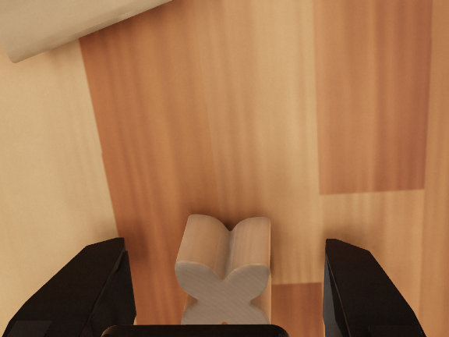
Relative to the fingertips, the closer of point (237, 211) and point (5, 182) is point (237, 211).
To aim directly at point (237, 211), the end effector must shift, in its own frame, up.
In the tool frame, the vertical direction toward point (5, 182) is up.
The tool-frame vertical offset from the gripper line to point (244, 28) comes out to 6.4 centimetres up.
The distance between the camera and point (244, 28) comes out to 14.1 centimetres.
